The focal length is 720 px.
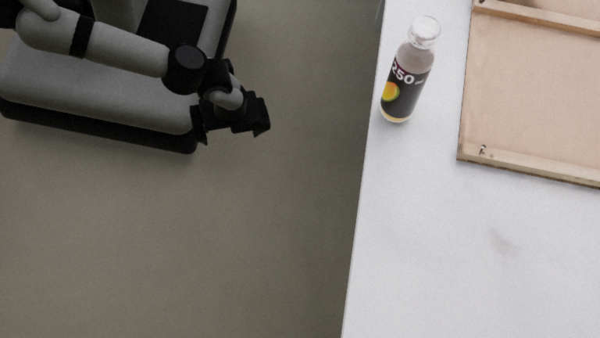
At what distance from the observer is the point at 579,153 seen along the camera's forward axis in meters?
1.044

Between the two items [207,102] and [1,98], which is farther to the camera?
[1,98]

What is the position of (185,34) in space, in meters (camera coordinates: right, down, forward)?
(-0.275, -0.324, 1.745)

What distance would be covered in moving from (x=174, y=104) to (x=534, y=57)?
84.5 centimetres

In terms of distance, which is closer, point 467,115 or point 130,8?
point 467,115

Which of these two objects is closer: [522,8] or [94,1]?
[522,8]

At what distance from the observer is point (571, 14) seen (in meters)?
1.166

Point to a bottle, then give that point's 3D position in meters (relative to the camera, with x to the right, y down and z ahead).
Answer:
[420,63], at (0.153, -0.133, 0.920)

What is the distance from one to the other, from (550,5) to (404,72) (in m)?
0.383

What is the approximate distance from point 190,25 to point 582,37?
95.0 cm

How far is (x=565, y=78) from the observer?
3.625 feet

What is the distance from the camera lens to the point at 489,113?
3.491 ft

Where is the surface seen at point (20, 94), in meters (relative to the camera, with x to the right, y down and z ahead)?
(-0.642, -0.171, 1.666)

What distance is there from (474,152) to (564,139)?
14.7 cm

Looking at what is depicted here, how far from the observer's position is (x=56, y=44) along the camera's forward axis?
106.3 centimetres

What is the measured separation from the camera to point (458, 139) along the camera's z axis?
41.06 inches

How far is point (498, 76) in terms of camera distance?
1096 millimetres

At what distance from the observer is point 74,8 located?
5.410 feet
